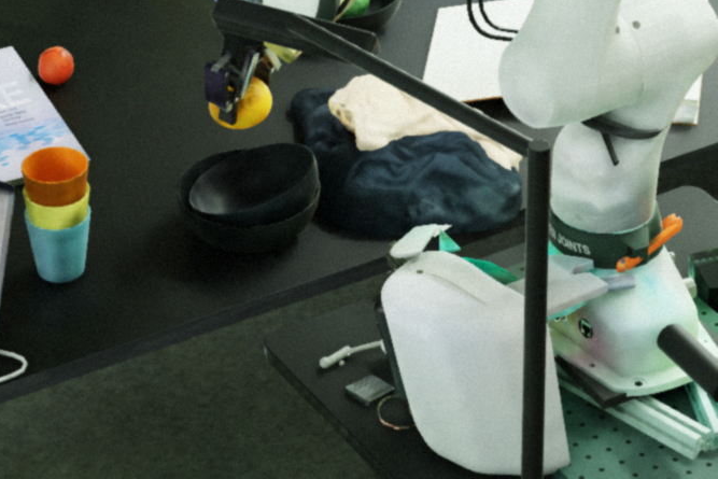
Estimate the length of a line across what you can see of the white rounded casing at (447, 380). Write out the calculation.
True size ≈ 24.7 cm
Endpoints: (446, 458), (450, 238)
Apparent size = √((450 − 446)² + (458 − 238)²) = 220 px
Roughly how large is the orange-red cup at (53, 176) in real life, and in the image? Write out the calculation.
True size ≈ 7.4 cm
Endpoints: (22, 176), (86, 176)
Apparent size = 86 − 22 = 64 px
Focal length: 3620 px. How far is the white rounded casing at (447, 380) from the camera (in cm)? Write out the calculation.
Distance from the camera = focal length × true size ÷ apparent size = 3620 × 24.7 ÷ 220 = 406.4 cm
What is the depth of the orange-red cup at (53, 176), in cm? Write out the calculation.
Distance from the camera = focal length × true size ÷ apparent size = 3620 × 7.4 ÷ 64 = 418.6 cm
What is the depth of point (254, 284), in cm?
421.1
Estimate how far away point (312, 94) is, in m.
4.513
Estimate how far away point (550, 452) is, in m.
3.796
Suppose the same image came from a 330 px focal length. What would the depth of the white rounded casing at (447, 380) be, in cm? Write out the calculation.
Distance from the camera = focal length × true size ÷ apparent size = 330 × 24.7 ÷ 220 = 37.0 cm
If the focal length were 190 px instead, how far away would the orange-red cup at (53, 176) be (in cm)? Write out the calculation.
Distance from the camera = focal length × true size ÷ apparent size = 190 × 7.4 ÷ 64 = 22.0 cm
